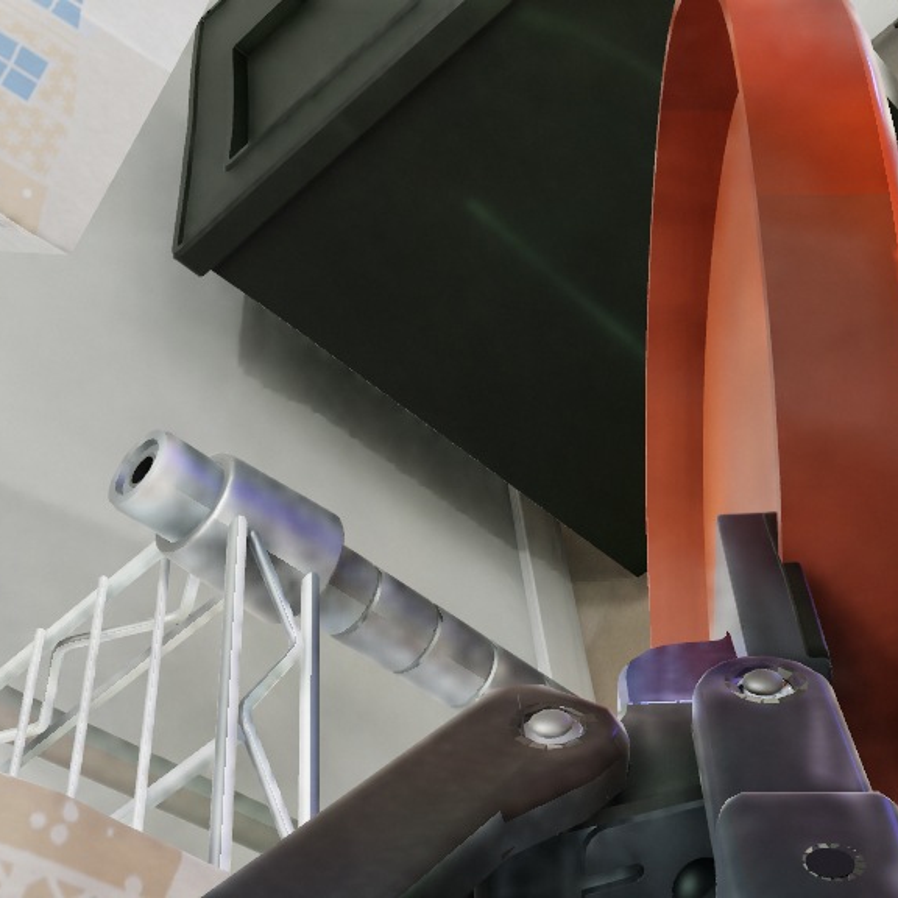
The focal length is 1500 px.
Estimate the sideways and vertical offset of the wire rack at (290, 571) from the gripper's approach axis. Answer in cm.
left by 11.2, down by 10.6

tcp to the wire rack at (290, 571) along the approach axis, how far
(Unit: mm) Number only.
234

